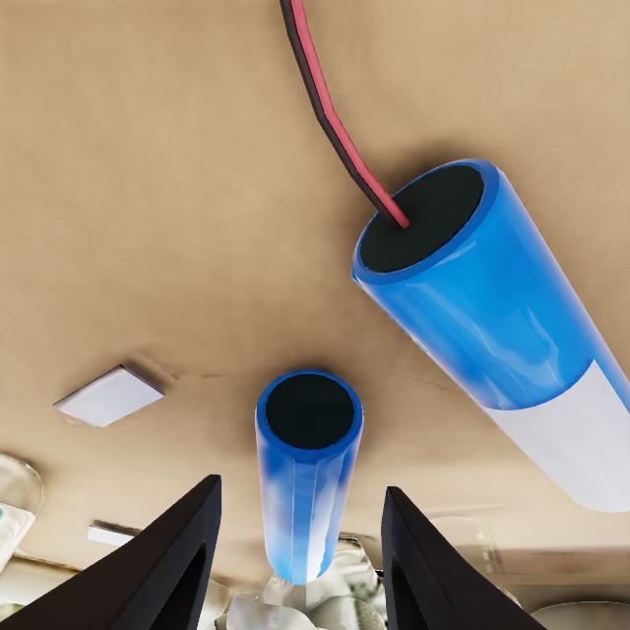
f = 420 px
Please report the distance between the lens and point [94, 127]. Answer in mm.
61
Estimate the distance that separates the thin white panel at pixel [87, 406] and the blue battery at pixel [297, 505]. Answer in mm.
57
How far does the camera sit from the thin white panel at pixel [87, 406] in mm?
104
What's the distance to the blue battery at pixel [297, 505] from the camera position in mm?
89
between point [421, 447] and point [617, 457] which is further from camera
point [421, 447]
